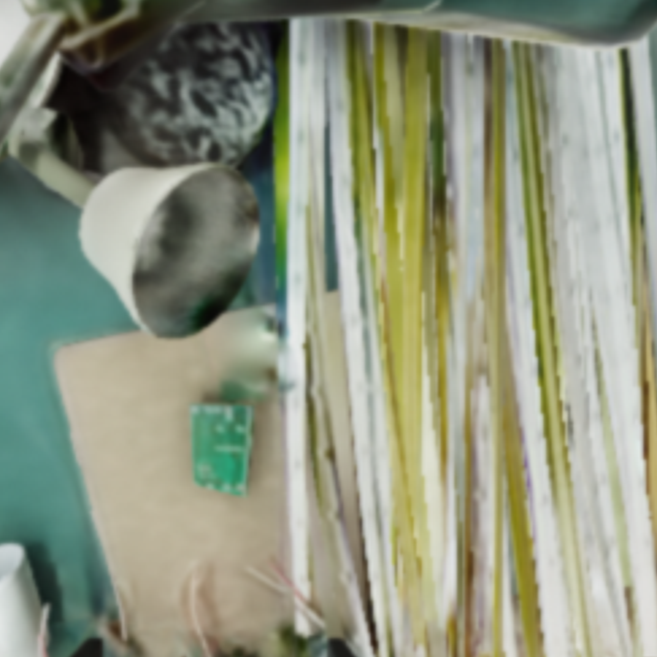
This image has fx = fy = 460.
### How much distance separates the camera from point (323, 339)?
Seen from the camera, point (323, 339) lies at a depth of 0.180 m.

### At what distance from the camera does the green circuit board located at (233, 460) appear?
The green circuit board located at (233, 460) has a depth from the camera of 0.174 m.

### distance from camera to point (347, 185)?
From where the picture was taken, point (347, 185) is about 0.162 m away.

### How far into the scene is point (279, 125), counting from the camera?
Point (279, 125) lies at roughly 0.157 m from the camera.

### Could you estimate how far point (596, 539) is from the camera?
Point (596, 539) sits 0.203 m from the camera.

### need distance the green circuit board located at (233, 460) to point (323, 339)
The green circuit board located at (233, 460) and point (323, 339) sit about 0.057 m from each other.

